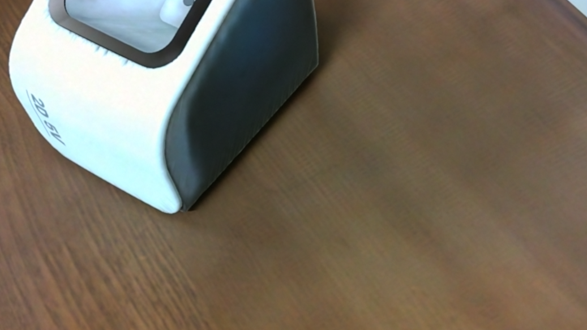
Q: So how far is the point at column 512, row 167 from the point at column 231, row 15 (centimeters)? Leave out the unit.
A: 11.9
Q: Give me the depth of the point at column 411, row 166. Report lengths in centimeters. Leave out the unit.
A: 50.4
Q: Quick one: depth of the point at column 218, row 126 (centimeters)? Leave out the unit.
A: 50.0
